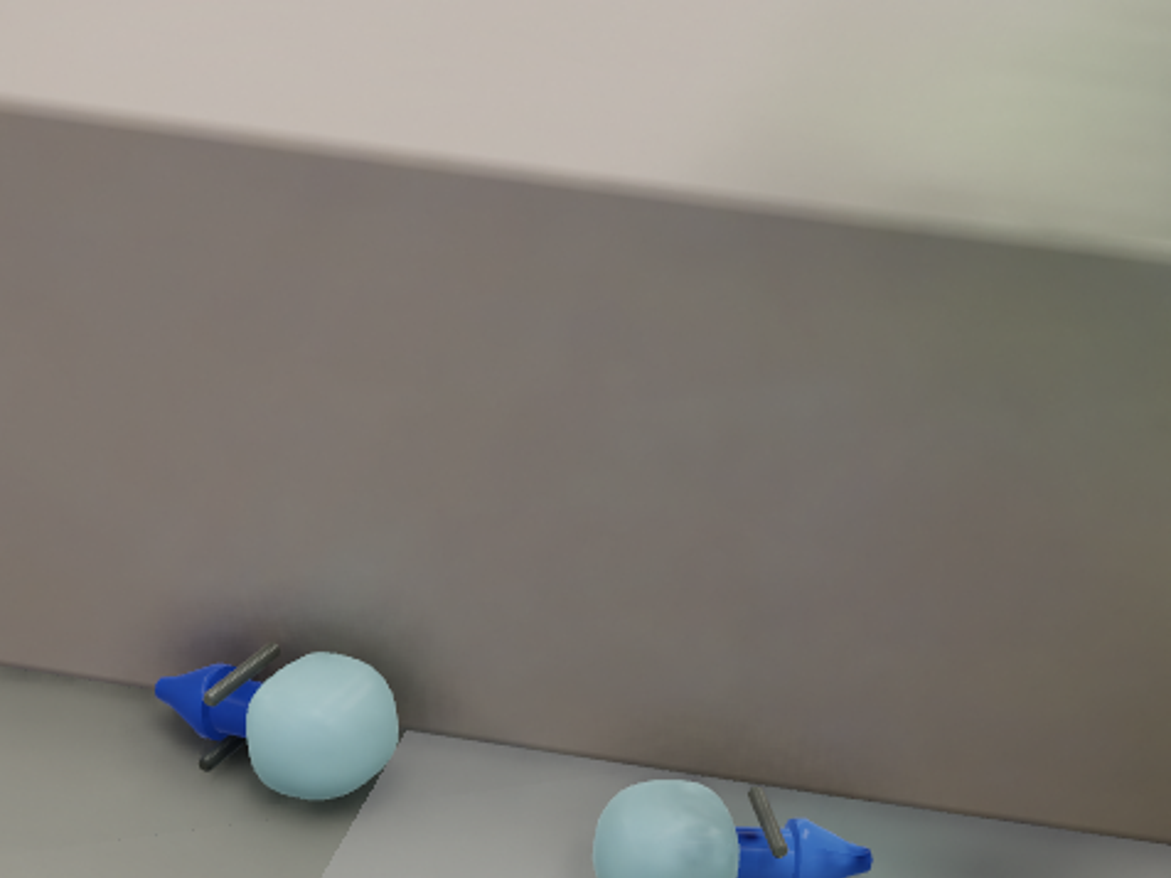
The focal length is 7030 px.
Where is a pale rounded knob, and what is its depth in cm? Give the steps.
Location: (677, 852)
Edges: (593, 854), (870, 854)
Size in the image = 870 - 593 = 277 px
Real size ≈ 2.4 cm
Depth = focal length * real size / size in the image = 7030 * 2.4 / 277 = 60.9 cm
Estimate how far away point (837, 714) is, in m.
0.61
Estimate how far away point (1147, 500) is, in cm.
58.7
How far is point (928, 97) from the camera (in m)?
0.60
